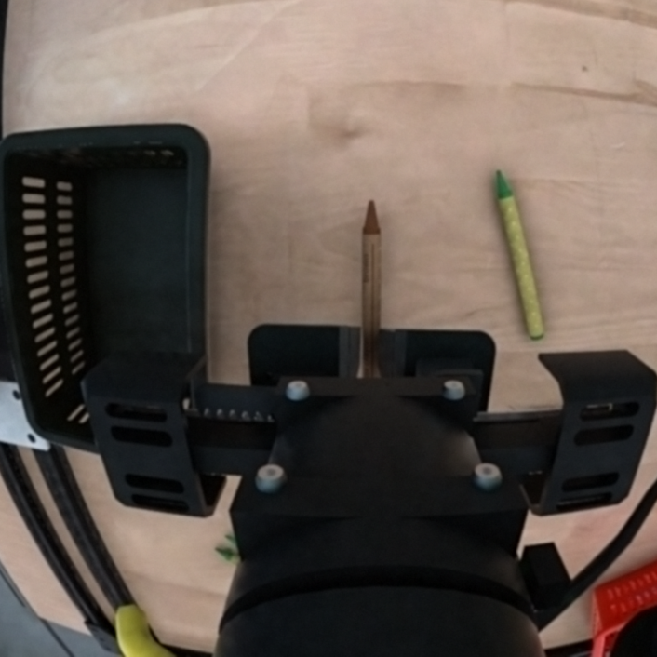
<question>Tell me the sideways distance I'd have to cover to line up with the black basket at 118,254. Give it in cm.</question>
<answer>Left 13.8 cm</answer>
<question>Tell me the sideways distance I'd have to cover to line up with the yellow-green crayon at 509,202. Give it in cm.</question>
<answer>Right 6.7 cm</answer>
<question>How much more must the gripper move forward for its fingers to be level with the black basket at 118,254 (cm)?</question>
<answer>~2.3 cm</answer>
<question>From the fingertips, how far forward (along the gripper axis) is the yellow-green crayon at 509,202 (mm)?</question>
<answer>~16 mm</answer>
